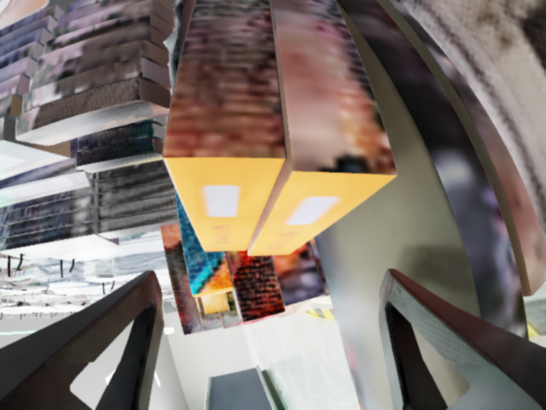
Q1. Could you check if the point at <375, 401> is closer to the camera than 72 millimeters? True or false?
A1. false

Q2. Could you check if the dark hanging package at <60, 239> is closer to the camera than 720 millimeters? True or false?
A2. true

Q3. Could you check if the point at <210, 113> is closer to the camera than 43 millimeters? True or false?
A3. false

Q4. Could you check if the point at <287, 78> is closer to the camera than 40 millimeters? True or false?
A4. false

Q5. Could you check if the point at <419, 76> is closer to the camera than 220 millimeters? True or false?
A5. true

